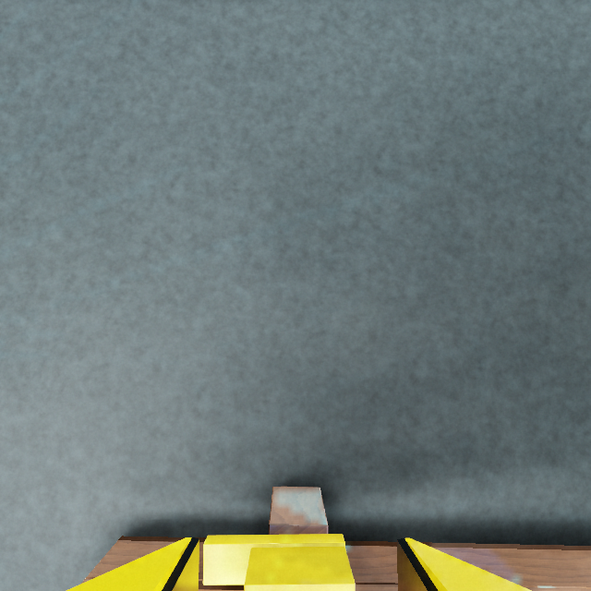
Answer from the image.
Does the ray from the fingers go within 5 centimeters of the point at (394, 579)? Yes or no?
yes
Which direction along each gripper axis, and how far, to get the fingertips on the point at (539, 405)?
right by 8.6 centimeters, then up by 3.4 centimeters, then forward by 4.3 centimeters
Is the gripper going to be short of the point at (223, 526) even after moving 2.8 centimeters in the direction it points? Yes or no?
yes
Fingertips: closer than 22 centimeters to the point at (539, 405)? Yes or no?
yes
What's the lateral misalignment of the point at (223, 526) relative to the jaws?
left by 2.4 centimeters
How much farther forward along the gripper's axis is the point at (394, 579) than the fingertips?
~1.8 centimeters
